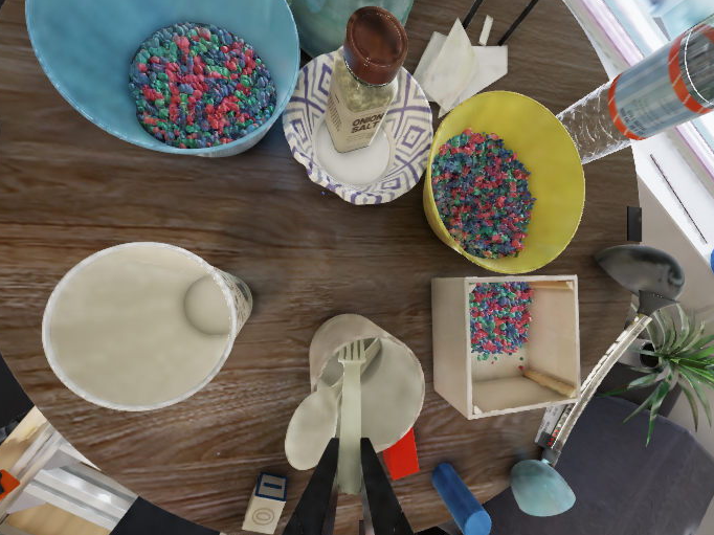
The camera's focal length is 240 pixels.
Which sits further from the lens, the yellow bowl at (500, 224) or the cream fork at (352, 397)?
The yellow bowl.
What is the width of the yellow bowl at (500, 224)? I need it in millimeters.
167 millimeters.
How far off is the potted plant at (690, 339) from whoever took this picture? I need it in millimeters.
754 millimeters.
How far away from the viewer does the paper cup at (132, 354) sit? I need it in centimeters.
15.6 centimeters.
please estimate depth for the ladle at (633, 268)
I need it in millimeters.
275 millimeters.
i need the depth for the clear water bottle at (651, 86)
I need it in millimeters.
185 millimeters.
